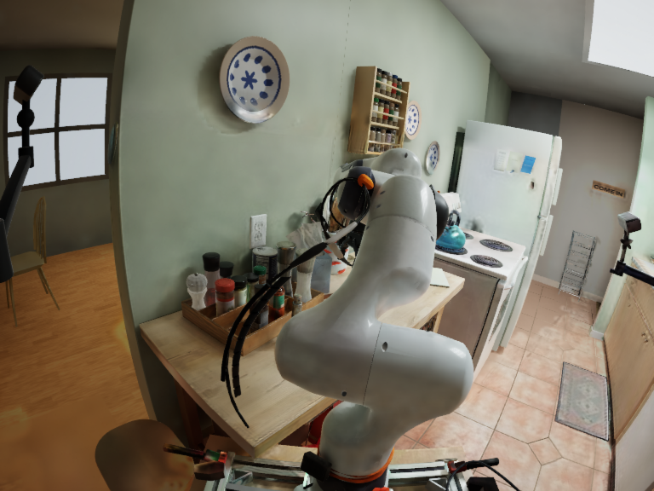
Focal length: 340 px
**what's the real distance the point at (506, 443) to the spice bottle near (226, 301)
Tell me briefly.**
69.2 in or so.

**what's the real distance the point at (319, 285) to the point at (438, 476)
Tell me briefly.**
29.3 in or so.

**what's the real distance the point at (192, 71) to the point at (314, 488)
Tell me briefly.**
38.6 in or so.

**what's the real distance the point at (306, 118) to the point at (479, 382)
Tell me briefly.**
80.3 in or so.

